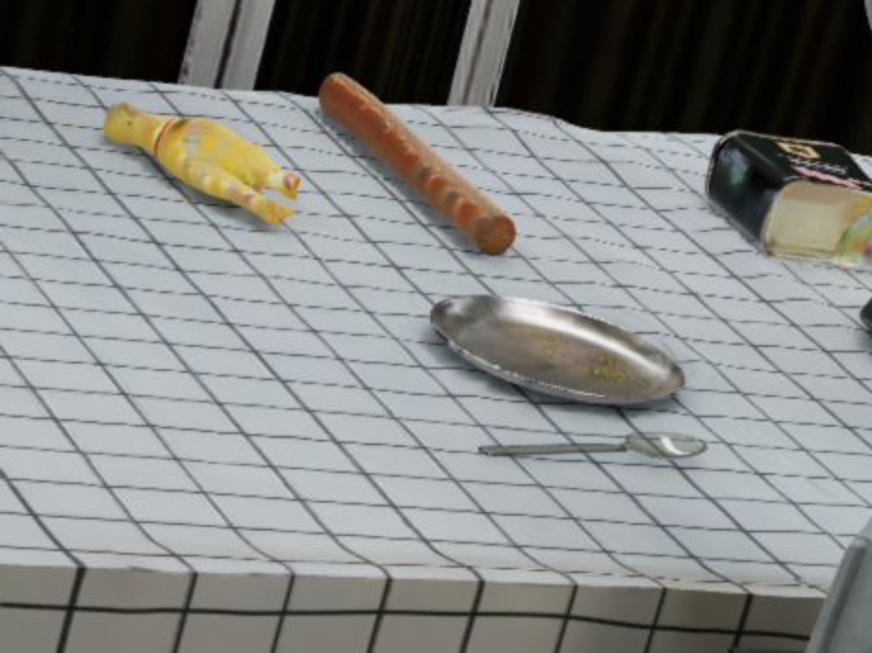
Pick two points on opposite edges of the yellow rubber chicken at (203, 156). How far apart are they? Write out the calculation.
True size ≈ 3.9 cm
Edges: (189, 185), (220, 124)
Size in pixels = √((220 − 189)² + (185 − 124)²) = 68 px
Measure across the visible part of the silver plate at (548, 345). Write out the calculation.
True size ≈ 13.8 cm
Edges: (430, 319), (684, 382)
Size in pixels = √((684 − 430)² + (382 − 319)²) = 262 px
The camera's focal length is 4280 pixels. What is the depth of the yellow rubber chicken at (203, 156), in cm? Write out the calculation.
Distance from the camera = focal length × true size ÷ size in pixels = 4280 × 3.9 ÷ 68 = 245.5 cm
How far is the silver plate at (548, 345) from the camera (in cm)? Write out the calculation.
Distance from the camera = focal length × true size ÷ size in pixels = 4280 × 13.8 ÷ 262 = 225.4 cm
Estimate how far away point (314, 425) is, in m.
2.064
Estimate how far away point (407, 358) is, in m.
2.199
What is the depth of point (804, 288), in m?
2.499
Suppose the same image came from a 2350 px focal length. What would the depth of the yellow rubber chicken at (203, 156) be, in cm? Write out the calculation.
Distance from the camera = focal length × true size ÷ size in pixels = 2350 × 3.9 ÷ 68 = 134.8 cm
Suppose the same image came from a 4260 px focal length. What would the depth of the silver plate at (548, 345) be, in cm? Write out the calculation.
Distance from the camera = focal length × true size ÷ size in pixels = 4260 × 13.8 ÷ 262 = 224.4 cm
